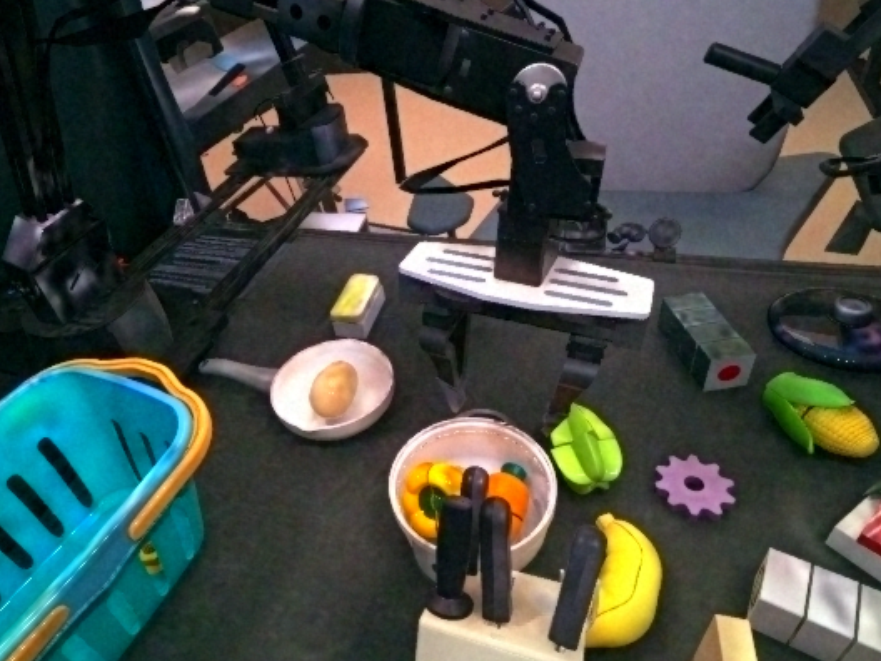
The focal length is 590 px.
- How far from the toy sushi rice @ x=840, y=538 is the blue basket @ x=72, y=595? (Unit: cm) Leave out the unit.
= 47.6
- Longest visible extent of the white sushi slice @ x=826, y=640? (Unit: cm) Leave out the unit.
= 5.0
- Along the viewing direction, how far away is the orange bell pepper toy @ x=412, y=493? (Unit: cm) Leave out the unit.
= 42.3
